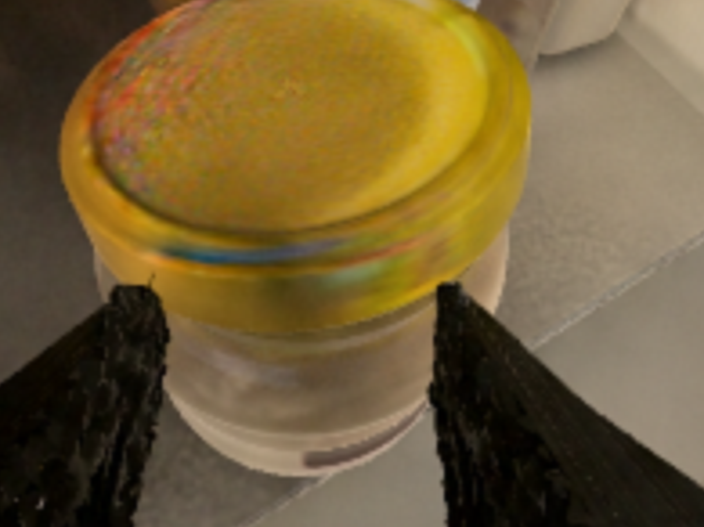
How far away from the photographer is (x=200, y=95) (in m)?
0.159

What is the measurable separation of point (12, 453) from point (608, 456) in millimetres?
51

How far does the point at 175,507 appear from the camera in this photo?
0.284 meters

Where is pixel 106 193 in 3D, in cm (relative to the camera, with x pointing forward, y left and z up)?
(13.8, 5.2, 1.6)

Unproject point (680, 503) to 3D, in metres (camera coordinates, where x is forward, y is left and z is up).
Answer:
(0.053, -0.026, -0.018)

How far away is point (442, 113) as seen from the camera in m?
0.147

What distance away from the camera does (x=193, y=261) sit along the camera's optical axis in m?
0.128

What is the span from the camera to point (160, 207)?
0.447 ft

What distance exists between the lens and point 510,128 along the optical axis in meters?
0.143

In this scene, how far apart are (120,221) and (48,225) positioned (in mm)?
224

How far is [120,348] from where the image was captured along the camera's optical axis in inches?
3.18

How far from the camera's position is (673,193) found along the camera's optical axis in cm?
36.1

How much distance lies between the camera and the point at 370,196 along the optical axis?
13.3 cm

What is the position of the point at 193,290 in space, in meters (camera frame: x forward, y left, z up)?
(0.132, 0.032, -0.004)
